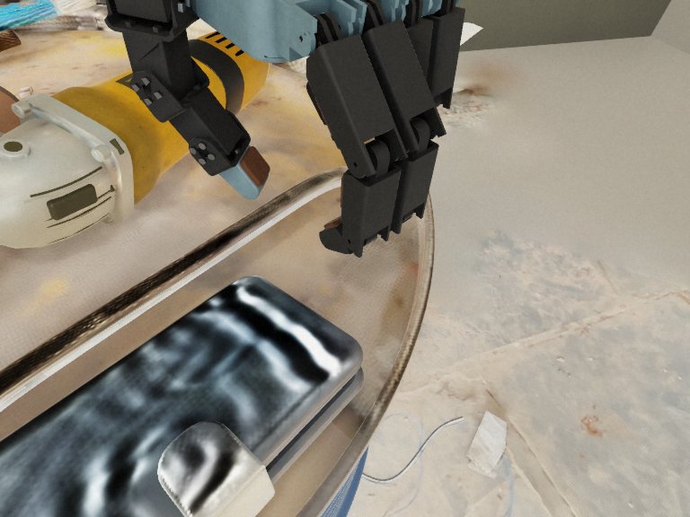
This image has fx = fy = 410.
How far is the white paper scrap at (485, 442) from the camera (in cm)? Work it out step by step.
Physical size ≈ 8.2 cm
Edge pixels: (474, 437), (504, 450)
Size in the image = √((504 − 474)² + (450 − 437)²) = 33 px
Distance from the camera = focal length × physical size ÷ size in the image = 410 × 8.2 ÷ 33 = 101.9 cm
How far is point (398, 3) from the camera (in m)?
0.172
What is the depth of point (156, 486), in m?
0.147
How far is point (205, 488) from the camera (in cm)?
14.2
